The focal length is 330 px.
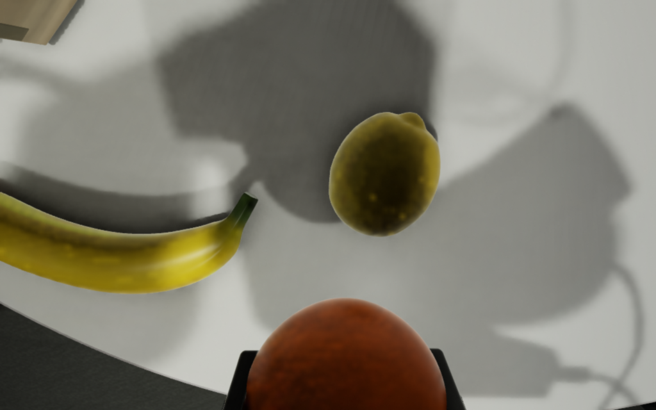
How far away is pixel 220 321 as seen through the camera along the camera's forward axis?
0.764 feet

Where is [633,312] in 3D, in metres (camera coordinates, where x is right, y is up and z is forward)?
(0.203, -0.071, 0.220)

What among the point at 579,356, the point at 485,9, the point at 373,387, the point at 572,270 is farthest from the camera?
the point at 579,356

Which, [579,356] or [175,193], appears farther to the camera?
[579,356]

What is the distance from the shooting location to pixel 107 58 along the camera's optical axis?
177 millimetres

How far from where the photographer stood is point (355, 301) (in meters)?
0.123

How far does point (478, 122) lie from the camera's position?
182 millimetres

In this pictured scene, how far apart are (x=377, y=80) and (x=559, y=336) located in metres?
0.212

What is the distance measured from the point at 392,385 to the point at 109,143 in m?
0.195

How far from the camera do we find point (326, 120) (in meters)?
0.184

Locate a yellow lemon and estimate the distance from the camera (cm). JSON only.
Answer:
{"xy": [368, 176], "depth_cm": 14.1}

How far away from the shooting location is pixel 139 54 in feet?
0.576

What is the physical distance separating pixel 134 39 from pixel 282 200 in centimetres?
11.5

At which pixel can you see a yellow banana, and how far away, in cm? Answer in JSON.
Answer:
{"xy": [166, 257], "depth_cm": 18.1}

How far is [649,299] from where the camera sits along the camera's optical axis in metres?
0.217

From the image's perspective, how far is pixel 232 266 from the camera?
21.8 centimetres

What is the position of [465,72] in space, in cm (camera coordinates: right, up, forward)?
(7.2, 6.9, 17.4)

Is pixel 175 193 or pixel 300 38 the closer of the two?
pixel 300 38

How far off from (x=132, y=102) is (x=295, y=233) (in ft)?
0.386
